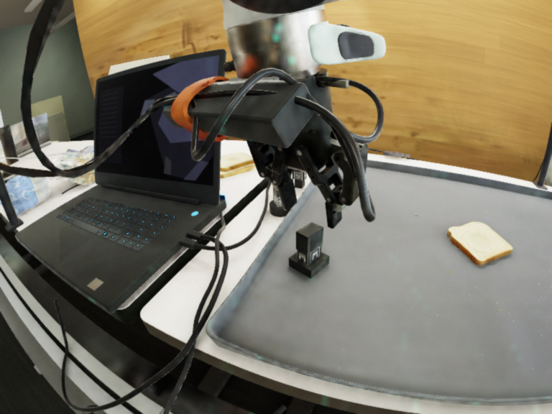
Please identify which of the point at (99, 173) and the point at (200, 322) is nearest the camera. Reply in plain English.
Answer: The point at (200, 322) is closest.
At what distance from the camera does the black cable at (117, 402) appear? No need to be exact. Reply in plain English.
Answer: 0.23 m, roughly.
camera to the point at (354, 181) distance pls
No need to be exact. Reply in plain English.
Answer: 0.24 m.
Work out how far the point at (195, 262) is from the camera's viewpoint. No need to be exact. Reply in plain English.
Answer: Estimated at 0.40 m.
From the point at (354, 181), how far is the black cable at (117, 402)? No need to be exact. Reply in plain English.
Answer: About 0.36 m.
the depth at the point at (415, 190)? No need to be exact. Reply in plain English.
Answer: That's 0.58 m.
